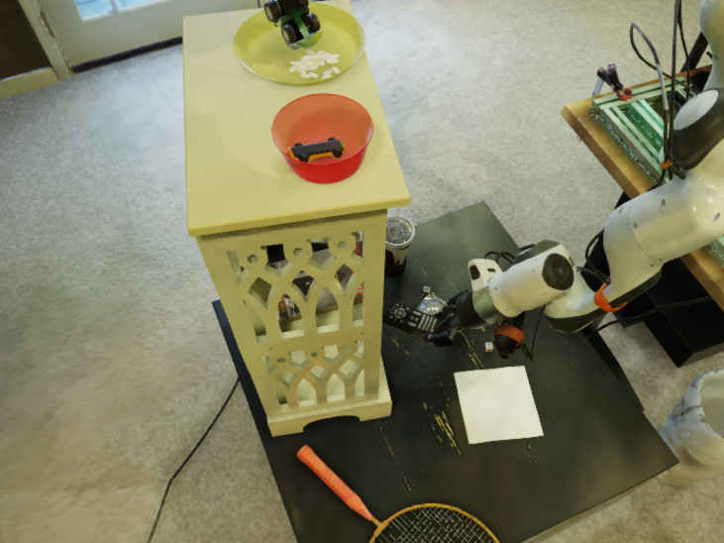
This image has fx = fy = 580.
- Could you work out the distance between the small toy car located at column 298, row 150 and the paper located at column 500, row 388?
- 0.86 metres.
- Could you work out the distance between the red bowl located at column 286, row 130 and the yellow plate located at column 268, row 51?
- 0.19 metres.
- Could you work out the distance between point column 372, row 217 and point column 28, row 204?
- 1.91 metres.
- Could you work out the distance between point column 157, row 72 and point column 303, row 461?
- 2.01 metres.
